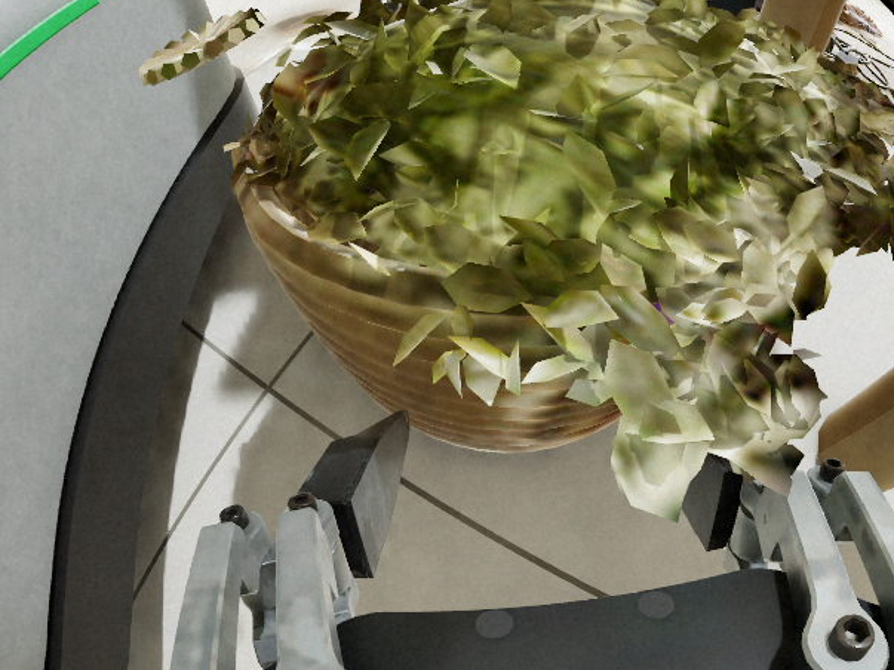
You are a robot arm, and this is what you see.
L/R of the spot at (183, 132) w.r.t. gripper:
Left.
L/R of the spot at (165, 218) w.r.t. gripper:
Left.
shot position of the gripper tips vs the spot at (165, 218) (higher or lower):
Lower.
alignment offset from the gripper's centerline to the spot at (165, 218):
17.5cm left, then 7.4cm up.
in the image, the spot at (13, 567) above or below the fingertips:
Below.
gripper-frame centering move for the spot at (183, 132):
18.3cm left, then 12.6cm up.
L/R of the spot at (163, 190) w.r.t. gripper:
Left.
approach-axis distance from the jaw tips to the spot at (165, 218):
6.3cm.
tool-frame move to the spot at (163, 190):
18.0cm left, then 9.0cm up, then 6.8cm forward.
